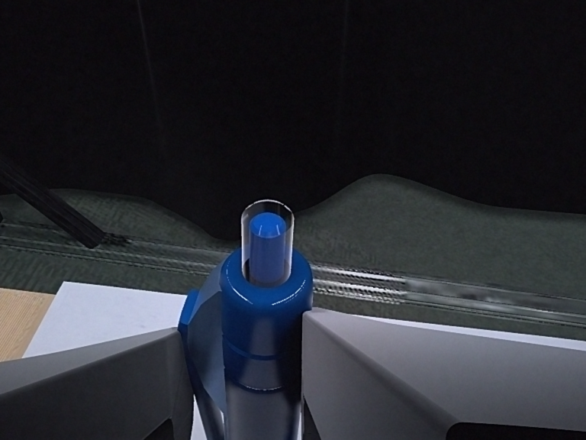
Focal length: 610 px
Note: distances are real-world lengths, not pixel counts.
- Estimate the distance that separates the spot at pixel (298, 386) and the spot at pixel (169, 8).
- 1.12 metres
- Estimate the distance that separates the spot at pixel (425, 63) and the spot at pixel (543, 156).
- 0.35 metres
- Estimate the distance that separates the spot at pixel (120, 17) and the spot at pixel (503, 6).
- 0.77 metres
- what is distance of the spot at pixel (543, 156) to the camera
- 1.43 metres
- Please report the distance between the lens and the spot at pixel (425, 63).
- 1.39 metres
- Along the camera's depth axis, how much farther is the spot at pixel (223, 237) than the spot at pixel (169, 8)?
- 0.35 metres
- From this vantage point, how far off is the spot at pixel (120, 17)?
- 1.22 metres
